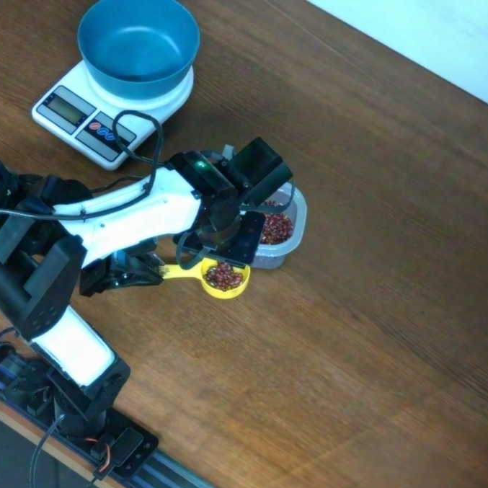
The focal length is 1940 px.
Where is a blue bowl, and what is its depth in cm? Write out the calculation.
Position in the image: (112, 45)
Endpoints: (80, 50), (197, 50)
Apparent span = 197 − 80 = 117 px
True span ≈ 16.1 cm
Distance from the camera = focal length × true span ÷ apparent span = 1940 × 16.1 ÷ 117 = 267.0 cm
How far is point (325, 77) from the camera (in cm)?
277.2
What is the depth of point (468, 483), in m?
2.412
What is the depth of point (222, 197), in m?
2.175
